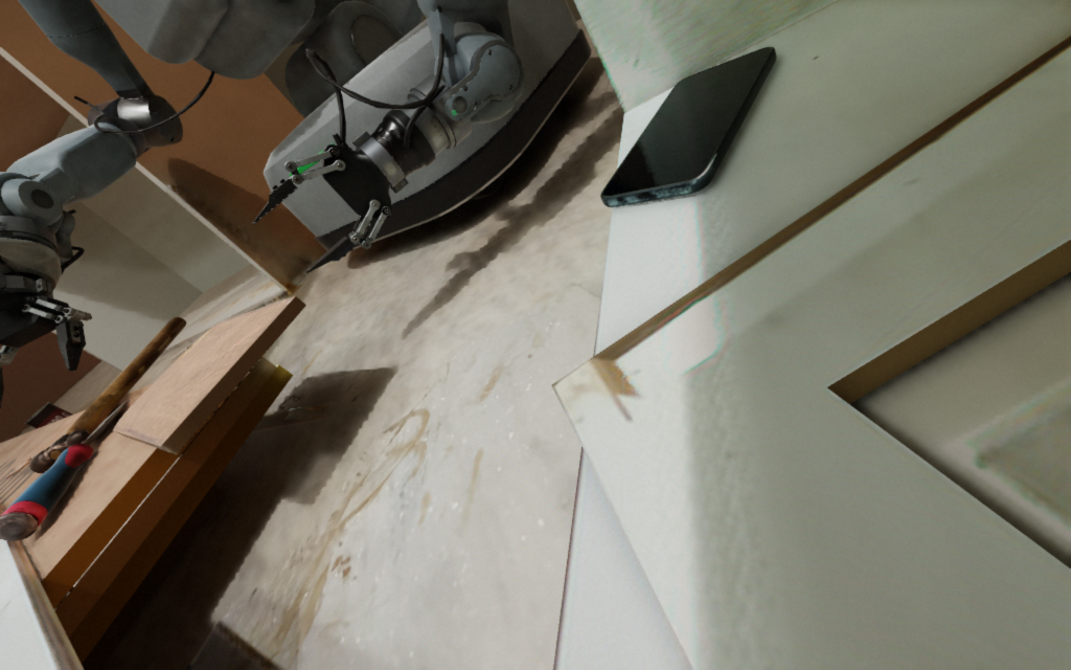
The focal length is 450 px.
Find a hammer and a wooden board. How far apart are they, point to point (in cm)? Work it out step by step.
Hammer: pixel (44, 458), depth ≈ 58.3 cm
Wooden board: pixel (164, 428), depth ≈ 38.9 cm
Offset across the image ≈ 32.7 cm
Depth offset = 58.3 − 38.9 = 19.4 cm
Straight-line distance = √(offset across the image² + depth offset²) = √(32.7² + 19.4²) = 38.0 cm
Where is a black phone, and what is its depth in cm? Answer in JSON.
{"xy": [714, 92], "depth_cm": 33.1}
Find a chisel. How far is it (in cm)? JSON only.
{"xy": [13, 525], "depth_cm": 41.3}
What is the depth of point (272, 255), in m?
1.134
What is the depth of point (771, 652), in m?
0.104
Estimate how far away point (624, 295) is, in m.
0.247
